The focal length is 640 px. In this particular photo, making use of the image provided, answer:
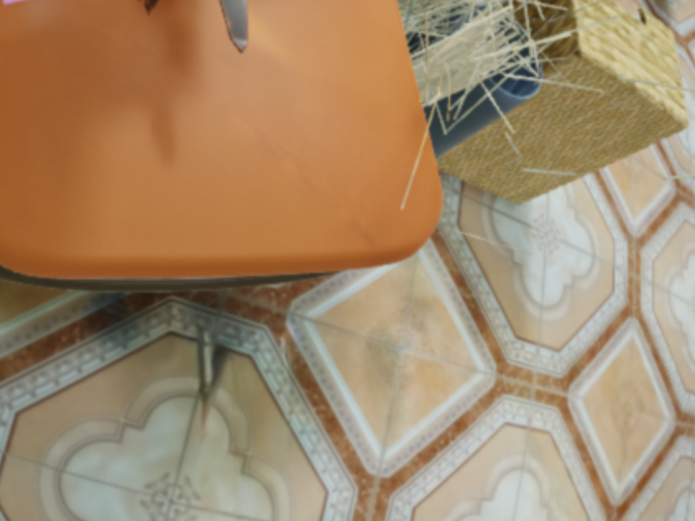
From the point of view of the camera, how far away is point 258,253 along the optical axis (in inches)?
16.89

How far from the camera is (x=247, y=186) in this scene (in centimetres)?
43.3

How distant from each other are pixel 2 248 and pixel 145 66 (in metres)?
0.160

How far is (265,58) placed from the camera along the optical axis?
0.464 meters

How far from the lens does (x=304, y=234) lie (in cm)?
44.9

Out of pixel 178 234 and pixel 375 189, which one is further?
pixel 375 189

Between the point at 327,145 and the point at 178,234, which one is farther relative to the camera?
the point at 327,145

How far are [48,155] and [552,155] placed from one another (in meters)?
0.843

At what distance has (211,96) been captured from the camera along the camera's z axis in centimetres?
43.3

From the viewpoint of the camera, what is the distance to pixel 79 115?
0.381 metres

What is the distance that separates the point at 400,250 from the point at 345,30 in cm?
18.9

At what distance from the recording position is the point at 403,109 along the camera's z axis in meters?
0.522

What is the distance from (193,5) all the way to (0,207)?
21.0cm

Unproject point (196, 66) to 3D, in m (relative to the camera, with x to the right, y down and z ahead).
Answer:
(-0.106, -0.138, 0.432)

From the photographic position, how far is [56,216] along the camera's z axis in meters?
0.363

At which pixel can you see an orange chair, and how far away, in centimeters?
(145, 193), 39.5 centimeters

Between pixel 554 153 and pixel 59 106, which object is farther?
pixel 554 153

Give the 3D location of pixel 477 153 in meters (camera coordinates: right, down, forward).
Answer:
(0.219, -0.174, 1.050)
